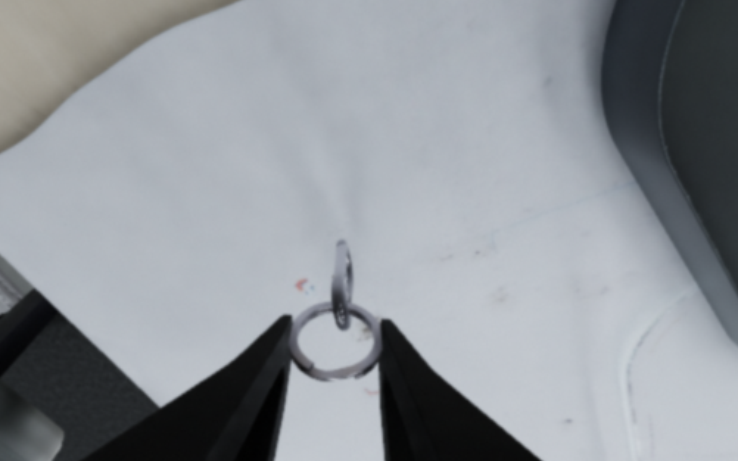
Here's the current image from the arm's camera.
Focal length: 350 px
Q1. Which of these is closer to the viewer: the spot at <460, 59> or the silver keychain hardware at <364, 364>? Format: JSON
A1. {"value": "silver keychain hardware at <364, 364>"}

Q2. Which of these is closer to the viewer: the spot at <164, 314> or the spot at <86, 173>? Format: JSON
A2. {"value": "spot at <86, 173>"}

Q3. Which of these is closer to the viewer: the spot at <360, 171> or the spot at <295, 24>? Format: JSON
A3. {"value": "spot at <295, 24>"}

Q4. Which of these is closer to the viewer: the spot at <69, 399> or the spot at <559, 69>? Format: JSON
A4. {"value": "spot at <559, 69>"}

